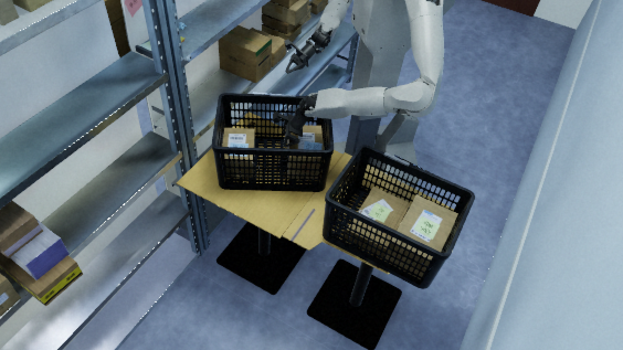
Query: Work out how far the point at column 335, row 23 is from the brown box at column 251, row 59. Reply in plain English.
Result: It comes to 1.4 ft.
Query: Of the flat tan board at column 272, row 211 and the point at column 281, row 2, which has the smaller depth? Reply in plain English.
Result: It looks like the flat tan board at column 272, row 211 is nearer.
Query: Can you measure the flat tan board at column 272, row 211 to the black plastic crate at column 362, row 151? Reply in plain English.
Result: Estimated: 1.5 ft.
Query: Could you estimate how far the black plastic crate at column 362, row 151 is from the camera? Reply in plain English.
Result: I'd say 6.3 ft.
